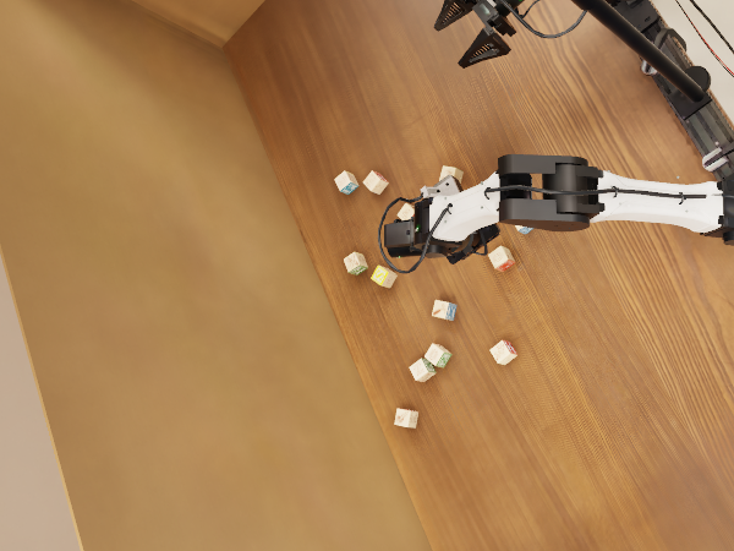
Q1. please estimate depth for the spot at <187, 120>
A1. 2.07 m

Q2. Is the spot at <213, 152> nearer than 4.4 m to the camera or not?
A2. Yes

Q3. Compared with the spot at <596, 521>, is the spot at <388, 442> farther from the camera?
A3. Yes

Q4. What distance is the spot at <190, 52> from the camera at?
A4. 2.25 m

